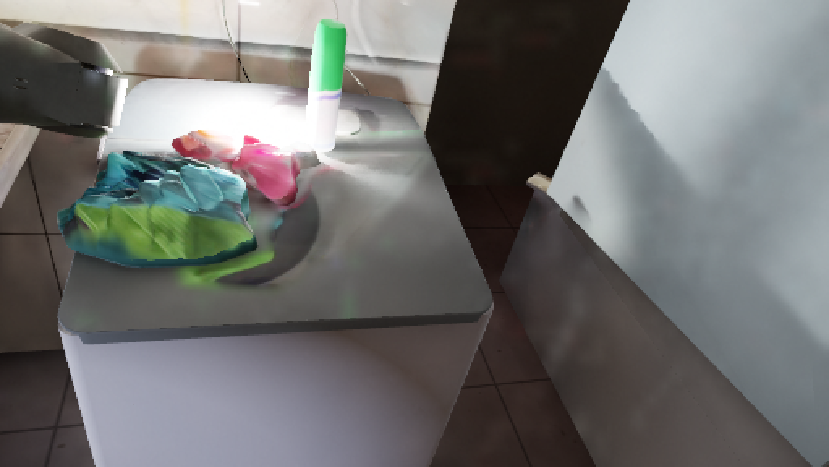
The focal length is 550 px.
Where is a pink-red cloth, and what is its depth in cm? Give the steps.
Position in the image: (250, 166)
Endpoints: (238, 157), (296, 183)
Apparent size = sqrt((296 - 238)^2 + (183 - 157)^2) = 64 px
Physical size ≈ 10.4 cm
Distance = focal length * physical size / apparent size = 550 * 10.4 / 64 = 89.4 cm
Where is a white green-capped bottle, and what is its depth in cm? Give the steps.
Position in the image: (319, 114)
Endpoints: (319, 152), (332, 19)
Apparent size = sqrt((332 - 319)^2 + (152 - 19)^2) = 134 px
Physical size ≈ 24.2 cm
Distance = focal length * physical size / apparent size = 550 * 24.2 / 134 = 99.3 cm
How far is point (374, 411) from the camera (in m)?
0.948
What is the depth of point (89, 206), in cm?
75.8
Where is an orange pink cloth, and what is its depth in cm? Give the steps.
Position in the image: (224, 148)
Endpoints: (179, 136), (239, 156)
Apparent size = sqrt((239 - 179)^2 + (156 - 136)^2) = 63 px
Physical size ≈ 11.0 cm
Distance = focal length * physical size / apparent size = 550 * 11.0 / 63 = 96.0 cm
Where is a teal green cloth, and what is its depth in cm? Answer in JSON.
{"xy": [182, 218], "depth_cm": 78.9}
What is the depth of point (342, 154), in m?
1.071
